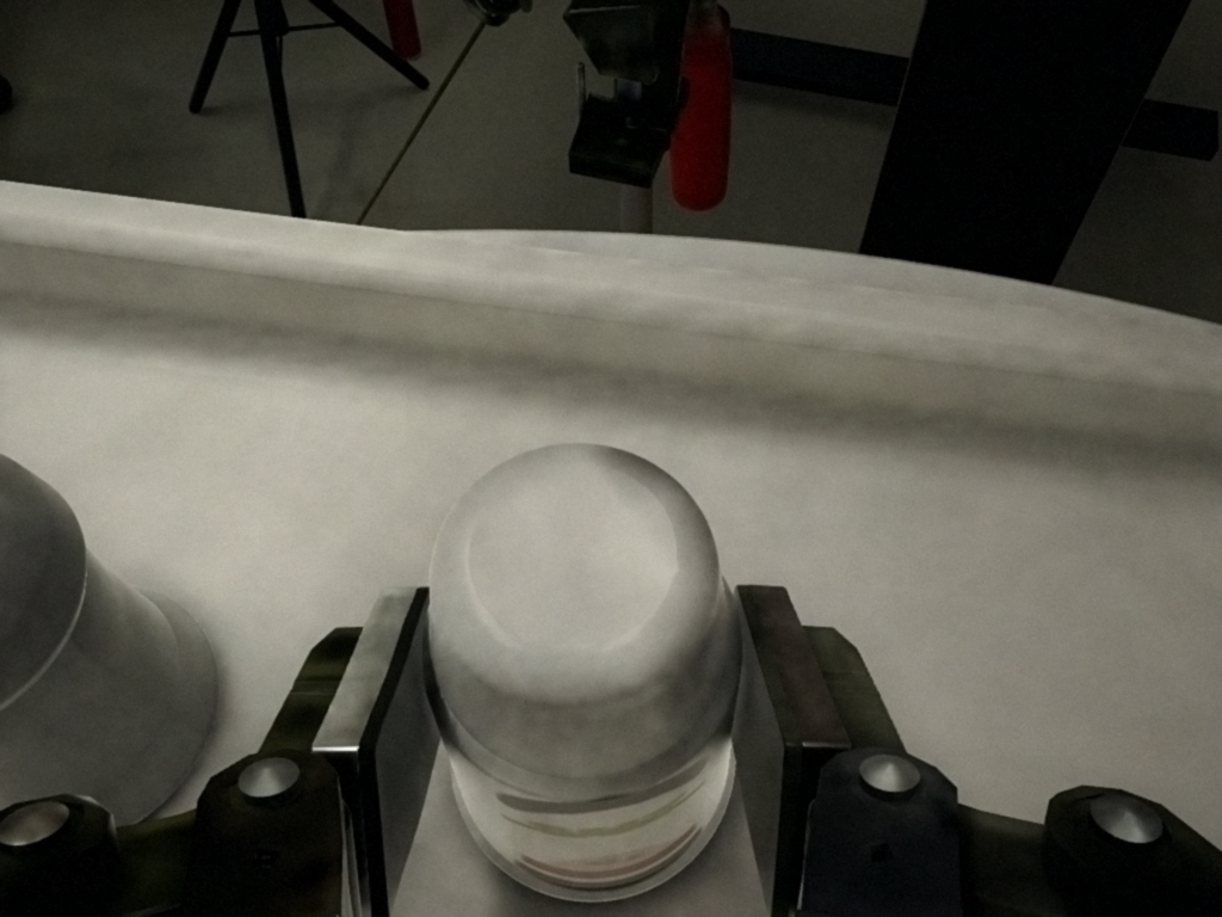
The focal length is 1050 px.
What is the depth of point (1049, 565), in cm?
18.3
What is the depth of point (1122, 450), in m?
0.19
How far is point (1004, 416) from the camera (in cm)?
19.0
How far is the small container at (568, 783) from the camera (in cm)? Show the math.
Real size ≈ 3.7 cm
Opposite edges: (422, 672), (741, 672)
Size in the image = 741 - 422 = 319 px
Depth = focal length × real size / size in the image = 1050 × 3.7 / 319 = 12.2 cm
